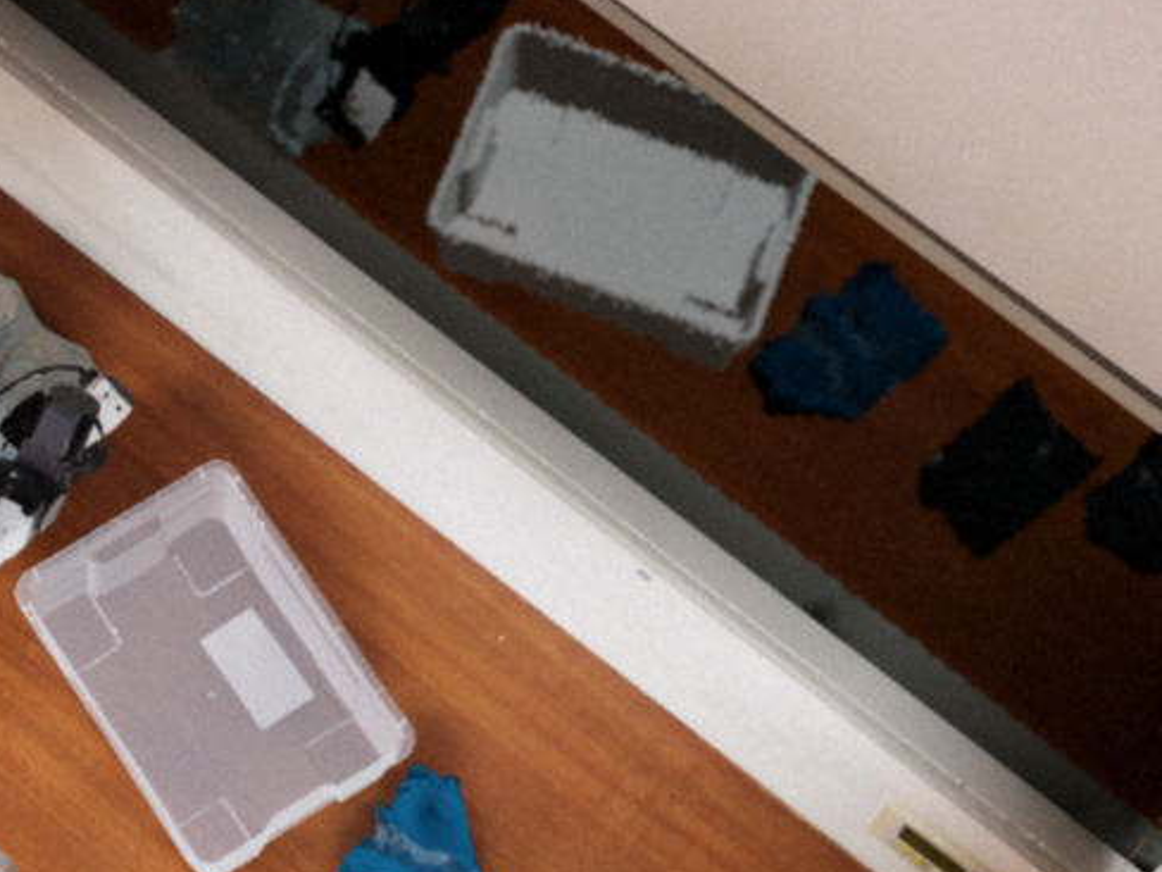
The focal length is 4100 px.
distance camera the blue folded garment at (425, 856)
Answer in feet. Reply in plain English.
14.3ft or so.
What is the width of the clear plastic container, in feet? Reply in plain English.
I'd put it at 0.9ft.
